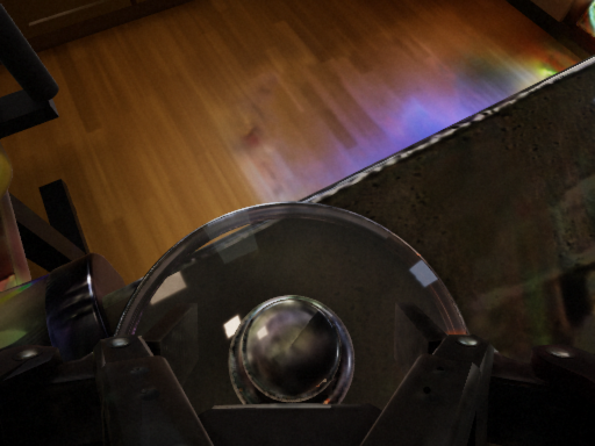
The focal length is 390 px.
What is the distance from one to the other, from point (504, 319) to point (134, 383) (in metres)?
0.22

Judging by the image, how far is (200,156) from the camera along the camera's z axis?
1402 mm

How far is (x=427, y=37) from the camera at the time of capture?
169.4 cm

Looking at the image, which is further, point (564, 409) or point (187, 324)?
point (187, 324)

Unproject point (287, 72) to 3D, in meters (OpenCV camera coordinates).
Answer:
(-0.040, -0.611, 1.595)

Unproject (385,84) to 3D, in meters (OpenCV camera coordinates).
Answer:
(0.350, -0.554, 1.567)

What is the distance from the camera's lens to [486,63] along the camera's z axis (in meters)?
1.62

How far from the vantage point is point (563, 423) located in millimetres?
85

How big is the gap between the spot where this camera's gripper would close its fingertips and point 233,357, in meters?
0.06

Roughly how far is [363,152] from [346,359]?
1.28 m

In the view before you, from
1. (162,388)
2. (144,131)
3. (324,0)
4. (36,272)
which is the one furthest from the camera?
(324,0)

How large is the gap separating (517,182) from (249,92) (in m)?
1.41

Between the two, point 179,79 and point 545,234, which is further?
point 179,79

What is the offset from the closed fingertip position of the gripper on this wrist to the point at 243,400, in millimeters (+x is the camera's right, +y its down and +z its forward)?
(-24, 43, 30)

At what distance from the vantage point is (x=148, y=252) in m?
1.23

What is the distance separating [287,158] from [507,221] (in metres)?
1.18

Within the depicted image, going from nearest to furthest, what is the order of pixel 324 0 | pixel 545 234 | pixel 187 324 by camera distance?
pixel 187 324 < pixel 545 234 < pixel 324 0

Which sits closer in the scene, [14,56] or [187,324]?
[187,324]

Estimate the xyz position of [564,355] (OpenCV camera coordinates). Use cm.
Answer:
(5.9, 3.0, 8.7)

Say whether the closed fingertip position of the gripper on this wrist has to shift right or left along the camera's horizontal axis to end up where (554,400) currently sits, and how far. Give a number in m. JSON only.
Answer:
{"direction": "right", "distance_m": 0.057}

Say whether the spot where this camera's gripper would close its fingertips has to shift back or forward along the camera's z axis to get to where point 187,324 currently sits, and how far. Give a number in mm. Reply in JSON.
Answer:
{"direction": "back", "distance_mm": 21}

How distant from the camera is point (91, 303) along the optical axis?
0.721 ft

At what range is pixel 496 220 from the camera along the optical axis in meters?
0.25

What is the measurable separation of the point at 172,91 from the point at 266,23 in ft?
1.77

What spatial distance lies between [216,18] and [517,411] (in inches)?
77.14

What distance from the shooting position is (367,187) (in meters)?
0.27

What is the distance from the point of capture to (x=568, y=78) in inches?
12.31
